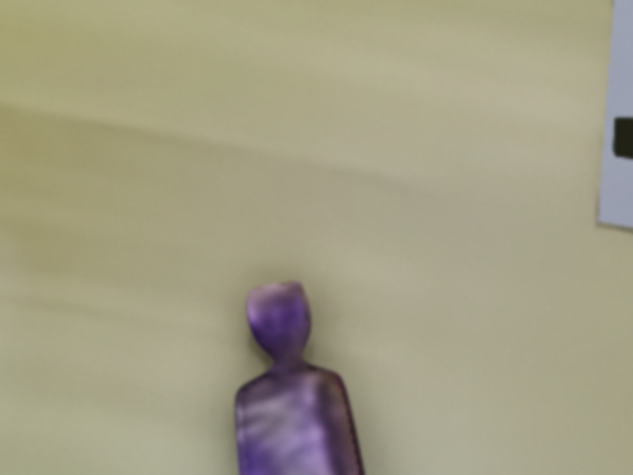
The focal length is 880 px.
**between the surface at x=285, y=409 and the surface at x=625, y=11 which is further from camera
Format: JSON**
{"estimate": "surface at x=625, y=11"}

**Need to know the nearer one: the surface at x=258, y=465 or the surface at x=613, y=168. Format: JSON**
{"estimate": "surface at x=258, y=465"}

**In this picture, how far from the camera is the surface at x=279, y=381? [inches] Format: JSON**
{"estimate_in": 6.6}

